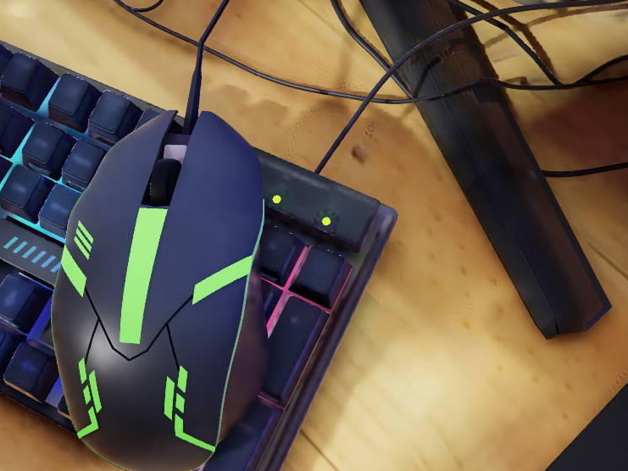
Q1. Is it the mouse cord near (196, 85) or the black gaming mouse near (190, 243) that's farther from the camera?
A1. the mouse cord

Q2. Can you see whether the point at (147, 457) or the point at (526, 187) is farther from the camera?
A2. the point at (526, 187)

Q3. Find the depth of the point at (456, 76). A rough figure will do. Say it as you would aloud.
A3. twenty-four centimetres

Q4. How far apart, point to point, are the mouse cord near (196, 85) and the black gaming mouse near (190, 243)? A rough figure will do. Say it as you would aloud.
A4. seven centimetres

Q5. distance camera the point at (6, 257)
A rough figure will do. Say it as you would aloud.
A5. twenty-one centimetres

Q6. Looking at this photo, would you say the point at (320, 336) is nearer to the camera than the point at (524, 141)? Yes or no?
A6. yes

